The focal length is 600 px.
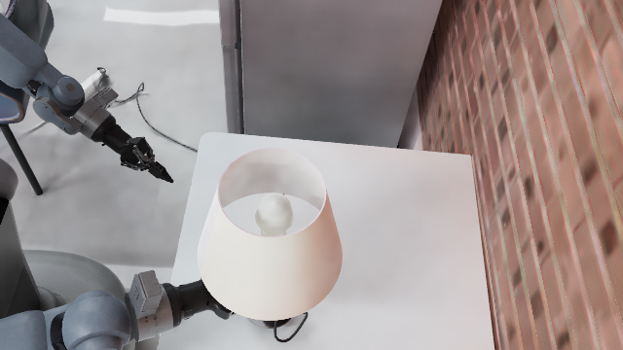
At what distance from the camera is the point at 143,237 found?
2.02 meters

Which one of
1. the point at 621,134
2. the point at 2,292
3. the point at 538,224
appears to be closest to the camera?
the point at 621,134

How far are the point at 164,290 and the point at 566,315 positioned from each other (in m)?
0.59

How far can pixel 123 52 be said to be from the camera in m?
2.50

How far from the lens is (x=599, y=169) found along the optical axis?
31.99 inches

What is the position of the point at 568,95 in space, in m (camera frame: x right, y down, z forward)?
(0.393, -0.121, 0.915)

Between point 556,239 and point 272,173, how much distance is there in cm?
45.0

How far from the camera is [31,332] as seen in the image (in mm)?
842

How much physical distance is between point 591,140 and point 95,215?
5.465ft

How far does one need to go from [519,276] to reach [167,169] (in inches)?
56.88

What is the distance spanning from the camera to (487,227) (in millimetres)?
1240

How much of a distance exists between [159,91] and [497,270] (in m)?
1.65

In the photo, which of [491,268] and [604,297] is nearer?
[604,297]

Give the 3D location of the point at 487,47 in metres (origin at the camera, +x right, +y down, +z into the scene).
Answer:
(0.386, -0.281, 1.319)

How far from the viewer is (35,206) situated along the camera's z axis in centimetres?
205.2

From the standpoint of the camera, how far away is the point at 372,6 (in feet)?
4.85

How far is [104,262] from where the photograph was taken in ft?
6.41

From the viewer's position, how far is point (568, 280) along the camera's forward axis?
0.88 metres

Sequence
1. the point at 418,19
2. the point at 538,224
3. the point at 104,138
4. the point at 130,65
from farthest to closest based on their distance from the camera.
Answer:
the point at 130,65 → the point at 418,19 → the point at 104,138 → the point at 538,224

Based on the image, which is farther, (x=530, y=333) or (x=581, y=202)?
(x=530, y=333)

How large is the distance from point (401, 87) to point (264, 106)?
408mm

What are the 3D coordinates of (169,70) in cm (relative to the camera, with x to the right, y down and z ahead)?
(-58.1, -42.9, 246.1)
